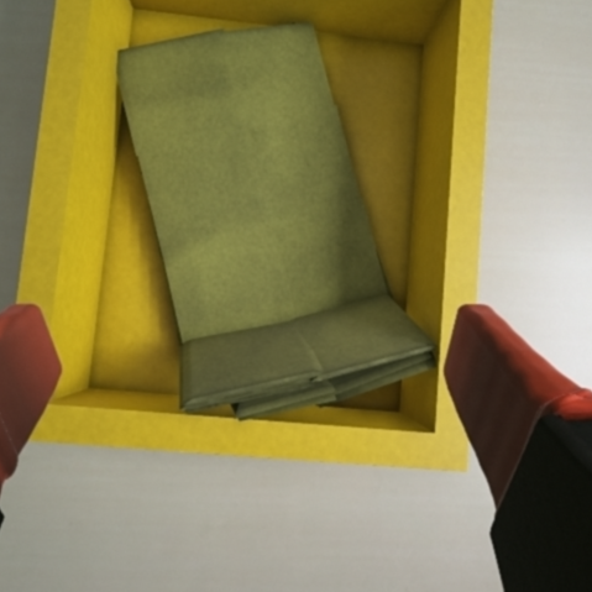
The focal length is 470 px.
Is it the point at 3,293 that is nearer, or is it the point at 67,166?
the point at 67,166

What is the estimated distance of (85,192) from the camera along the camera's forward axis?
31.7 cm

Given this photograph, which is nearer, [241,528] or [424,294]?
[424,294]

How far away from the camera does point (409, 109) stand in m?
0.389

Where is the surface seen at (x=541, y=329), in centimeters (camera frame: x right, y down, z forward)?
(20.0, 2.7, 38.8)

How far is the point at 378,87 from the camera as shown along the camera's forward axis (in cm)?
38.9

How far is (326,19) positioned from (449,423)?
0.314 m

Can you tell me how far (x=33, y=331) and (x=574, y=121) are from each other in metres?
0.446

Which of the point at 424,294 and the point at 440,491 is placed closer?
the point at 424,294

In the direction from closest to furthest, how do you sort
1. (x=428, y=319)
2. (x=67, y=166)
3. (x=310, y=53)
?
(x=67, y=166) < (x=428, y=319) < (x=310, y=53)

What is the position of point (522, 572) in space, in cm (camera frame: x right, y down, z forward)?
(3.8, 4.7, 8.1)

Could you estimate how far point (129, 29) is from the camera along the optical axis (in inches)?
14.72

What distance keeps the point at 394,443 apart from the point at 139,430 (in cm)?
15.5

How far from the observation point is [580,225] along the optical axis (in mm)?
397

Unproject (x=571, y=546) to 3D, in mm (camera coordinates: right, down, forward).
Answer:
(38, 35, 66)

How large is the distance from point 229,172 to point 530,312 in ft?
0.871

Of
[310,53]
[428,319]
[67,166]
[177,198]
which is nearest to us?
[67,166]

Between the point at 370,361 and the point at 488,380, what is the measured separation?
0.661 feet

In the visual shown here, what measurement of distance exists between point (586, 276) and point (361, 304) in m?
0.195

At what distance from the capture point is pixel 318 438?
289mm

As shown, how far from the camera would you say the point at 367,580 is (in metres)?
0.364

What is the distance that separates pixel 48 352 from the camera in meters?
0.114

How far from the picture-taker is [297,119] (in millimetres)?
367
